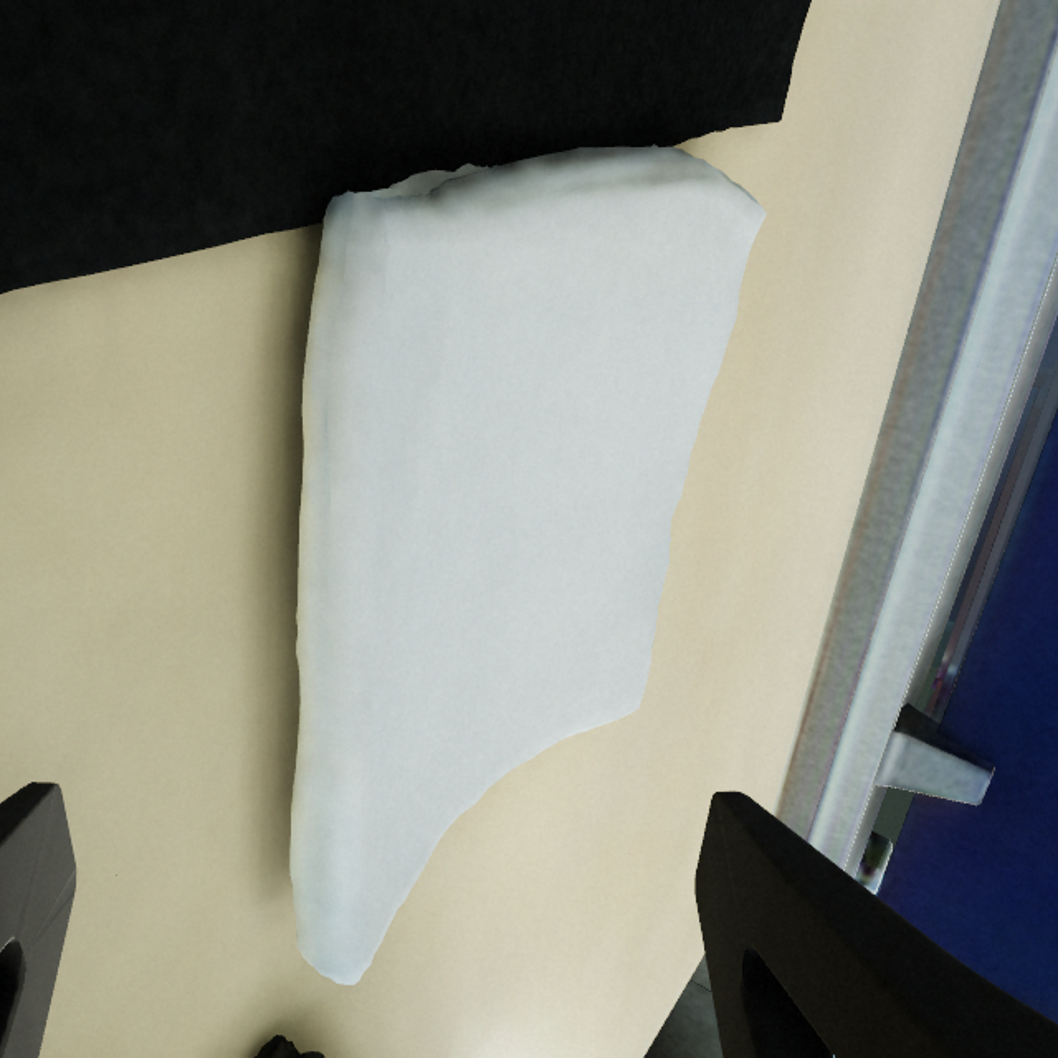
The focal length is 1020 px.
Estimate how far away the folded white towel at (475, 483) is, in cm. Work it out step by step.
Real size ≈ 17.3 cm
Endpoints: (347, 984), (561, 152)
Apparent size = sqrt((561 - 347)^2 + (984 - 152)^2) = 859 px
Distance from the camera = focal length * real size / apparent size = 1020 * 17.3 / 859 = 20.5 cm
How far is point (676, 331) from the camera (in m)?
0.26
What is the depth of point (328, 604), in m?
0.17
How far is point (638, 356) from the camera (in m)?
0.25
